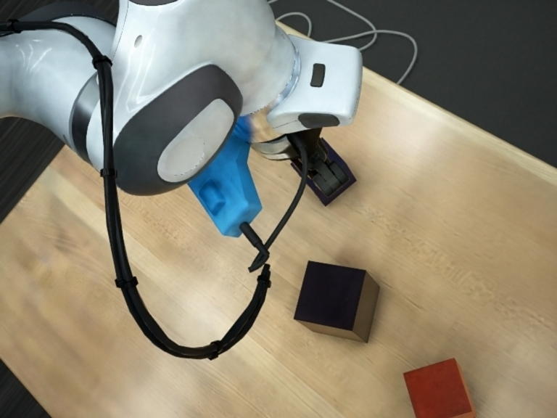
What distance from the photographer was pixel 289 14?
7.407 feet

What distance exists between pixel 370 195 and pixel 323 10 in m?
1.51

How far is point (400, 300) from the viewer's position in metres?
0.79

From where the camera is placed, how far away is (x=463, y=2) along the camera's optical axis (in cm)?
207.0

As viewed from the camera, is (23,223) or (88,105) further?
(23,223)

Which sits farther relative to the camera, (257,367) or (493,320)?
(257,367)

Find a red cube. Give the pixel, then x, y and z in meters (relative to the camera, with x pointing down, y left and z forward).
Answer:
(452, 393), at (0.168, -0.158, 0.648)

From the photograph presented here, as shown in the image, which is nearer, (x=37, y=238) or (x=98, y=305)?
(x=98, y=305)

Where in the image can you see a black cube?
[349, 312]

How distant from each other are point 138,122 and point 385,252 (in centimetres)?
42.3

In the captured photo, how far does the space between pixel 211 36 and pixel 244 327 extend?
0.699ft

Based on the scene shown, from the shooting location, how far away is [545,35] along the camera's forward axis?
1.95 meters

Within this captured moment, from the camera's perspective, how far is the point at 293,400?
31.22 inches

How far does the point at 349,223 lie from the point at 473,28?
1380 mm

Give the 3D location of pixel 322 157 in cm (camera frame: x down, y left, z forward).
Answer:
(-4.7, -4.0, 65.2)

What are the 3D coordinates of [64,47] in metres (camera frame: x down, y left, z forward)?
(-0.116, 0.154, 0.513)

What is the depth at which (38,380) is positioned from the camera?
0.92 metres

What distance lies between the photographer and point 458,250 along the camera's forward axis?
0.79 metres

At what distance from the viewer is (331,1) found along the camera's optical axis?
7.280 ft
